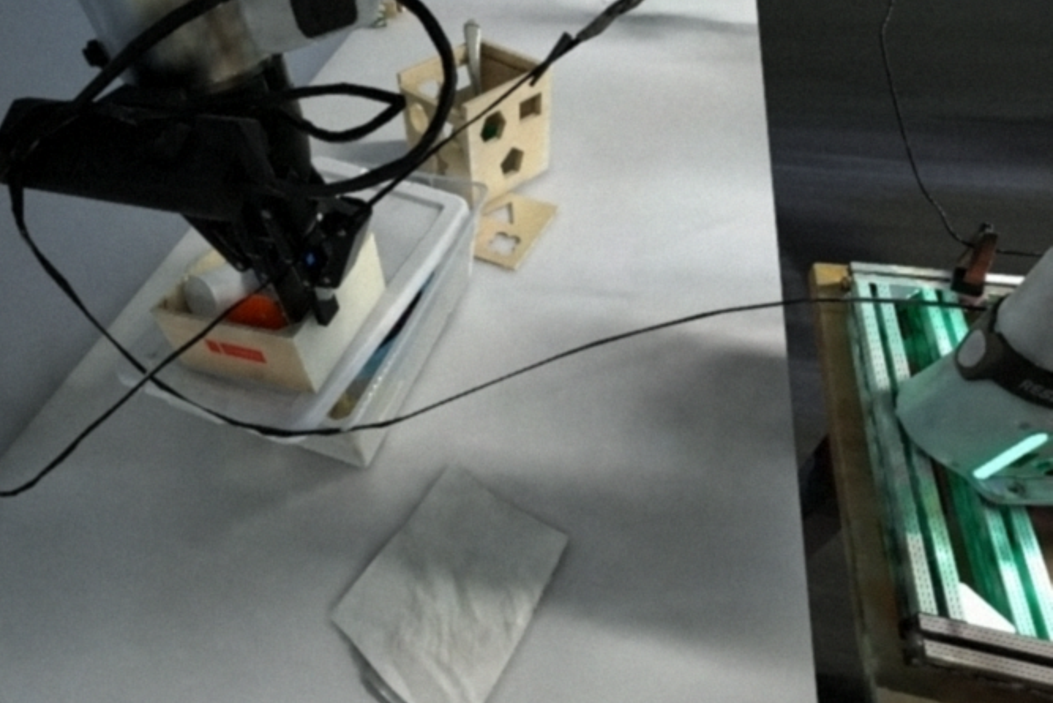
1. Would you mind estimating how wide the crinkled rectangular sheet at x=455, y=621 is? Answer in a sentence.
Side to side, the width of the crinkled rectangular sheet at x=455, y=621 is about 13.4 cm.
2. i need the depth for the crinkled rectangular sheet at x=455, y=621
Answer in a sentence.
The distance from the camera to the crinkled rectangular sheet at x=455, y=621 comes out to 45.1 cm.
